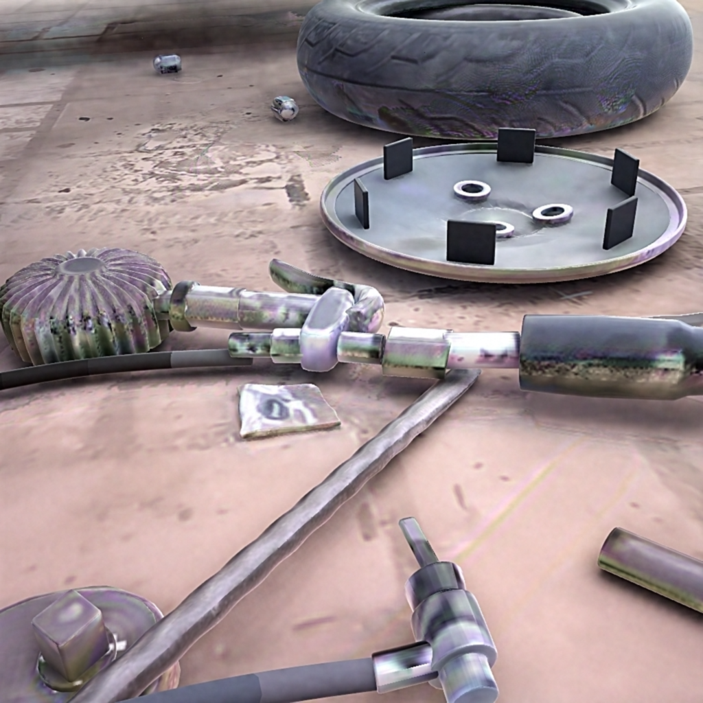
Query: What's the camera depth reading for the short metal rod at pixel (680, 587)?
Result: ~22.3 cm
Query: distance camera the grey hubcap at pixel (642, 223)
Result: ~43.7 cm
Query: What's the camera's distance to the grey metal bar at pixel (185, 624)?
Result: ~19.5 cm
Query: Which of the point at (461, 505) and the small flat packet at pixel (260, 408) is at the front, depth-wise?
Result: the point at (461, 505)
Query: Next, the distance between the grey metal bar at pixel (185, 624) and the grey hubcap at pixel (642, 223).
Result: ~34.2 cm
Query: Along the viewing direction, how far away is the silver washer at pixel (543, 219)?
Result: ~45.9 cm
Query: How much distance separates the camera from the point at (386, 383)?
Result: ~33.4 cm
